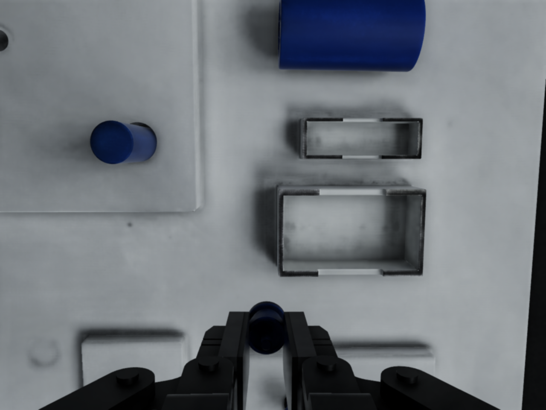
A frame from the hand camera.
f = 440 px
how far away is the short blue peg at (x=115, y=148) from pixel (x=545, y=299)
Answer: 223 millimeters.
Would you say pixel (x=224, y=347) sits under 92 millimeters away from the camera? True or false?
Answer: False.
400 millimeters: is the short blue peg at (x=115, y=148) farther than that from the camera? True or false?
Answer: False.
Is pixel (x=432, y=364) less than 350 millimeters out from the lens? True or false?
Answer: True.
